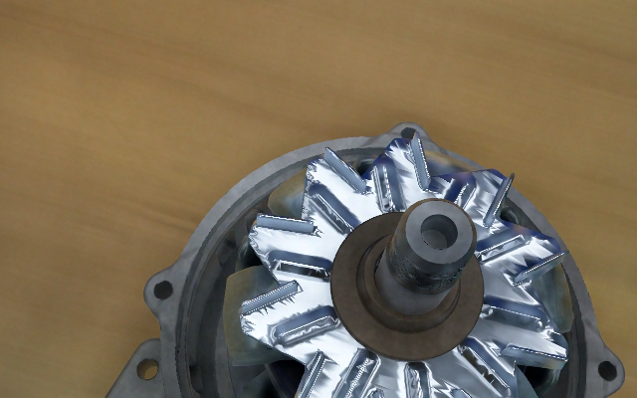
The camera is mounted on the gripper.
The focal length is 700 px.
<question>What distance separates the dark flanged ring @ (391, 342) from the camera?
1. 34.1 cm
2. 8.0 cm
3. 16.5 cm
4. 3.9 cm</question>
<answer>3</answer>
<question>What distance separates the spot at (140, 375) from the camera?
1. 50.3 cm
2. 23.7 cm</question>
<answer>2</answer>
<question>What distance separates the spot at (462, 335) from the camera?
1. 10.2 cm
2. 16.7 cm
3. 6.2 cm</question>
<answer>2</answer>
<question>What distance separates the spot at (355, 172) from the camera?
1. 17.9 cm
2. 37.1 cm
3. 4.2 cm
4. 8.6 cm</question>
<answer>1</answer>
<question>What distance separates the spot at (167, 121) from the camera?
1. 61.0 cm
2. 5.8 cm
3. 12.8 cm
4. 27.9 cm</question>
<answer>4</answer>
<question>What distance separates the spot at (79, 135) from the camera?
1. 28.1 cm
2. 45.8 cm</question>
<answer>1</answer>
